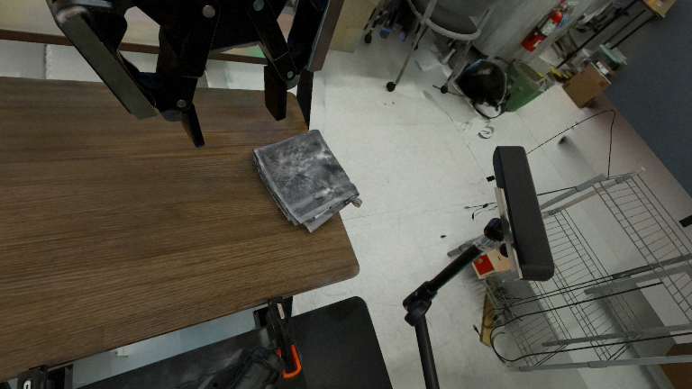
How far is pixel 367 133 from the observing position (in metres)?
1.852

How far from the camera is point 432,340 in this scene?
4.494 feet

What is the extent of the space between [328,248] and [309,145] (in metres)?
0.211

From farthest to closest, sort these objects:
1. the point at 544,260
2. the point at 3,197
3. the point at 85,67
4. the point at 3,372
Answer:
the point at 85,67 > the point at 3,197 > the point at 3,372 > the point at 544,260

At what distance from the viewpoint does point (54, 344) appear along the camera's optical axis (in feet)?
1.221

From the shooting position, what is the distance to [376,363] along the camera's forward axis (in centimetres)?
51.3

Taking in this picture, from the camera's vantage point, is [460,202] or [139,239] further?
[460,202]

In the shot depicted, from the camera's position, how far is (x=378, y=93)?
2096 mm

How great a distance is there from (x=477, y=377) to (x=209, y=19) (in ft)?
5.344

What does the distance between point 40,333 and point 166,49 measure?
40.9 centimetres

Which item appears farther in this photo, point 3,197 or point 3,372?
point 3,197

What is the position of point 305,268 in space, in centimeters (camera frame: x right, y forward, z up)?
(-6.9, 54.3, -12.8)

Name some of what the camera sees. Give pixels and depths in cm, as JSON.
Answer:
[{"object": "grey towel", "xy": [311, 182], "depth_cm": 60.4}]

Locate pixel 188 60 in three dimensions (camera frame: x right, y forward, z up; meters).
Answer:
(-0.080, 0.162, 0.068)

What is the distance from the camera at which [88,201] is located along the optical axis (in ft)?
1.510

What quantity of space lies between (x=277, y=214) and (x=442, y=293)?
3.913 ft

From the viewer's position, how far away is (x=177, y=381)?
397 mm

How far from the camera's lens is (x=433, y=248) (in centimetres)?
163.1
